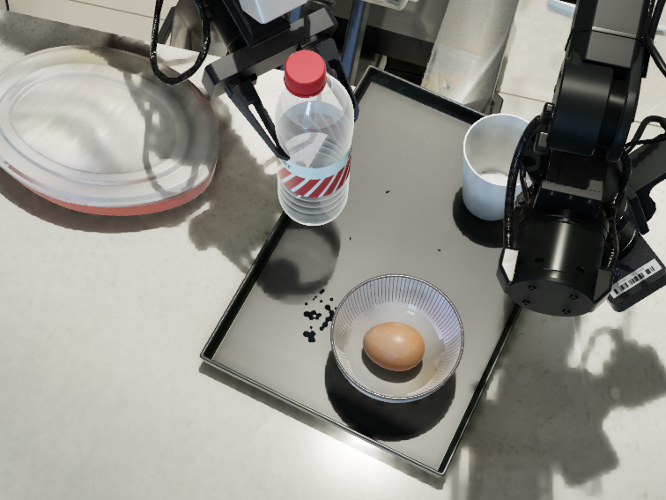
The distance from the camera to the point at (466, 207) is 45 inches.
From the lens, the clear water bottle at pixel (320, 153) is about 37 inches away.
The brown egg at pixel (391, 339) appears at a camera distance of 40 inches.
Between the oval kitchenware at pixel (85, 114) and the point at (37, 226), the distance is 5 inches.
The camera is separated from the point at (647, 469) by 41 inches.
The point at (173, 341) and the brown egg at pixel (391, 339) sit about 8 inches from each other.
The distance between the lens and the oval kitchenware at pixel (85, 114) is 44 inches.
Between the clear water bottle at pixel (320, 153) and the point at (483, 308), the distance is 10 inches.
